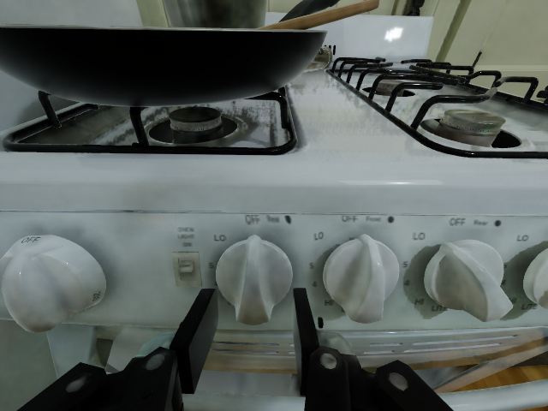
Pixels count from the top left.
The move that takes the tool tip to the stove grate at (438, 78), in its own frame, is 8.3 in to the right, 6.7 in up and 7.3 in forward.
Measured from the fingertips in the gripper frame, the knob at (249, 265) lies 0.1 in to the left, 0.6 in up and 0.4 in forward.
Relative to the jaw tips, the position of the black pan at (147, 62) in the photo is higher.
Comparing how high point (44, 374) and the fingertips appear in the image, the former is lower.
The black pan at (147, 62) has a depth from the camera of 4.0 in.
